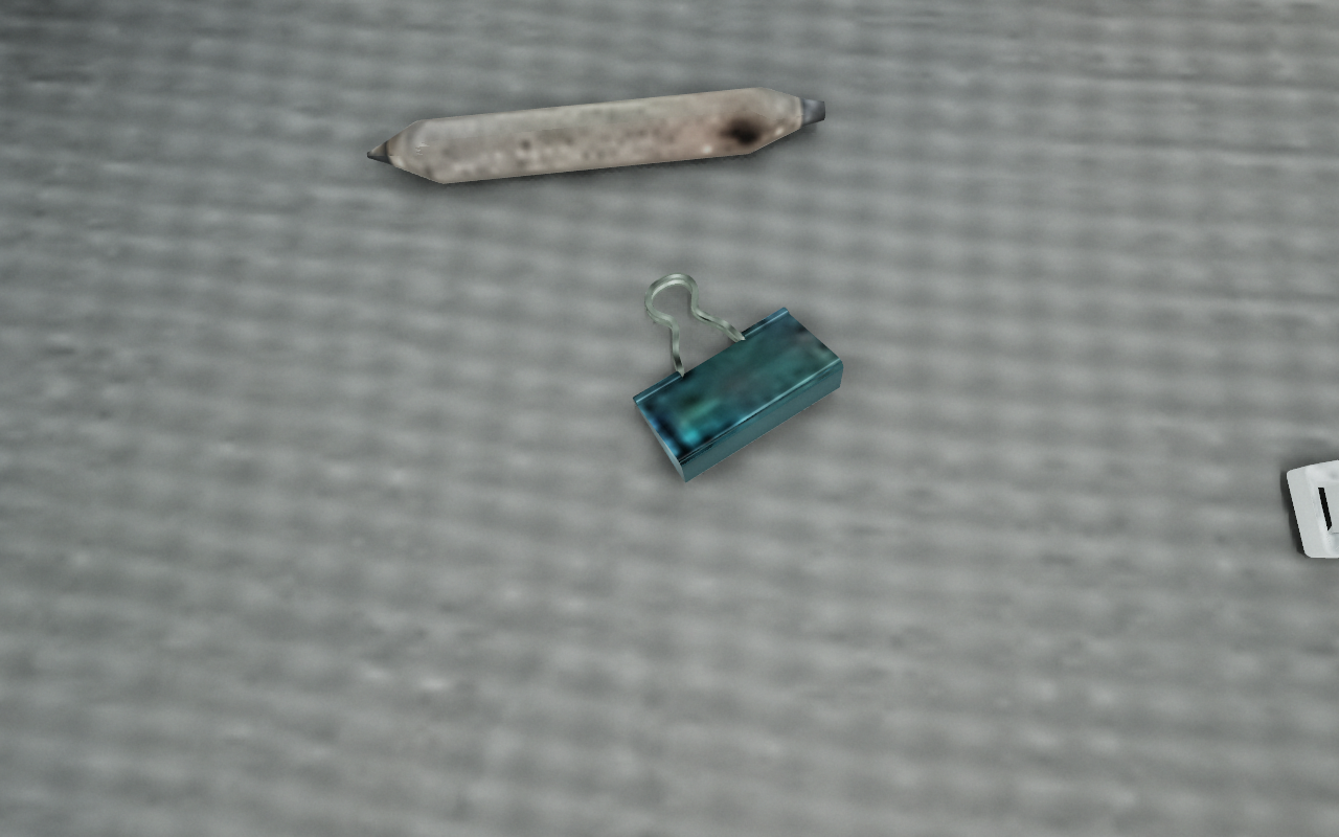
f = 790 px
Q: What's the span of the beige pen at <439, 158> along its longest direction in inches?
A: roughly 3.6 inches
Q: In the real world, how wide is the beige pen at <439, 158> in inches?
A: roughly 0.5 inches
